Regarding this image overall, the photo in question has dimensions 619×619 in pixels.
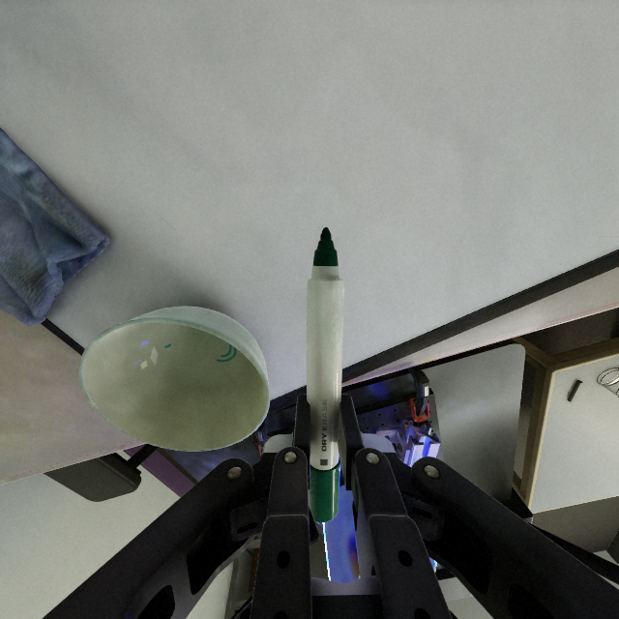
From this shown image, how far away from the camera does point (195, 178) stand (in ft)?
0.61

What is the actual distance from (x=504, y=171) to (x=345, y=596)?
28.1 cm

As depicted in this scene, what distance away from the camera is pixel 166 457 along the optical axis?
1.57m

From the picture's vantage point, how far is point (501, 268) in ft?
0.77

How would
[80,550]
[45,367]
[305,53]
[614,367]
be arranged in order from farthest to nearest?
[80,550] → [614,367] → [45,367] → [305,53]

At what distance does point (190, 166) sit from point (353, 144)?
13.2cm

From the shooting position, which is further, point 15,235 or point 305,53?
point 15,235

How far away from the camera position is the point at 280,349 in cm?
26.8

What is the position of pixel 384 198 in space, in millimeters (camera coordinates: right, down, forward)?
(66, -97, 199)

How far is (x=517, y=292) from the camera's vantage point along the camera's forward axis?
24.9cm

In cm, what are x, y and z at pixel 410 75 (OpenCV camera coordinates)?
(7.3, -16.8, 16.4)

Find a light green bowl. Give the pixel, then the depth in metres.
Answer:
(171, 370), 0.255 metres

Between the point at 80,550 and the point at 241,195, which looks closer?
the point at 241,195

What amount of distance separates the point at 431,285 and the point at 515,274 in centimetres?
8.8

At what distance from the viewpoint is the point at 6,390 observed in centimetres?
29.3

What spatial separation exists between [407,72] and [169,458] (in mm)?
2123

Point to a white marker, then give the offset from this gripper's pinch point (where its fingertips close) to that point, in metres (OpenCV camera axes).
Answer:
[329, 305], offset (0.001, -0.058, -0.028)

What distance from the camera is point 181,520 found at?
61 millimetres

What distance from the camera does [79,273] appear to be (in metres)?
0.22
